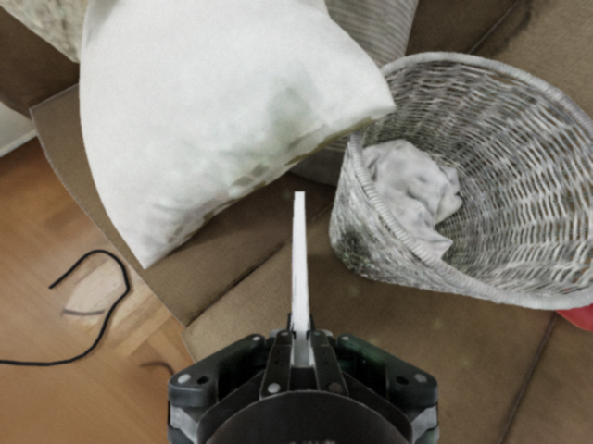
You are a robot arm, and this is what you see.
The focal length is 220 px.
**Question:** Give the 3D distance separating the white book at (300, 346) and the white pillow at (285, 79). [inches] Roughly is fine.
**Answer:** 8in

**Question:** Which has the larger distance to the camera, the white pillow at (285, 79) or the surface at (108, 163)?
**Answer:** The surface at (108, 163)

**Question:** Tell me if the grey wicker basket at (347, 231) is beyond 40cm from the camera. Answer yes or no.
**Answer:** No

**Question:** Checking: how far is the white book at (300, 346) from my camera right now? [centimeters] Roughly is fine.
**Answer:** 16cm

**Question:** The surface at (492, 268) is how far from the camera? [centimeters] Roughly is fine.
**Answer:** 28cm

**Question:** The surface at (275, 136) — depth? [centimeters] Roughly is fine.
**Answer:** 22cm

